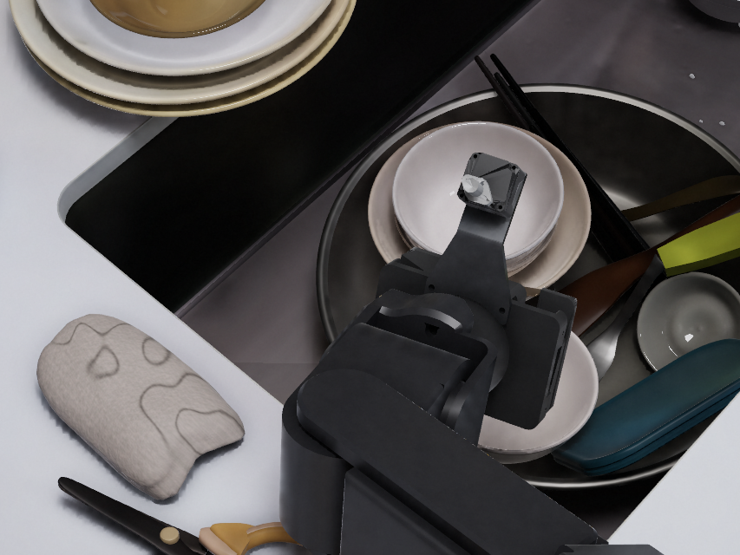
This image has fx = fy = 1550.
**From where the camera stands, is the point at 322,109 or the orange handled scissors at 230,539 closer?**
The orange handled scissors at 230,539.

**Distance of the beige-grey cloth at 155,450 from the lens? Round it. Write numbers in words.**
Thirty-one inches.

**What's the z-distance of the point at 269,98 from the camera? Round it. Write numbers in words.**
Forty inches.

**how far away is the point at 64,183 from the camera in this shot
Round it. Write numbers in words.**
Thirty-six inches.

